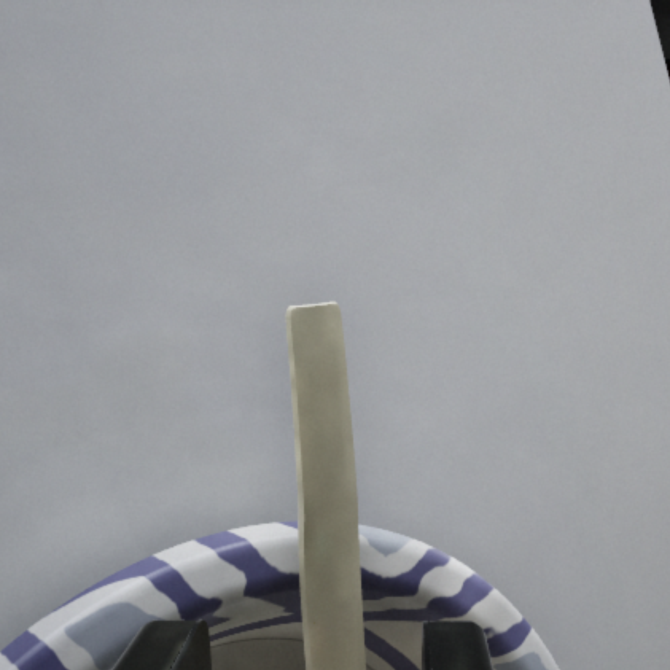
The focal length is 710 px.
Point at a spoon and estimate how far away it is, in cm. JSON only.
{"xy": [327, 588], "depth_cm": 12.5}
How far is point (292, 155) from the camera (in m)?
0.177
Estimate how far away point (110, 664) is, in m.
0.109
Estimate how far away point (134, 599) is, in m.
0.111
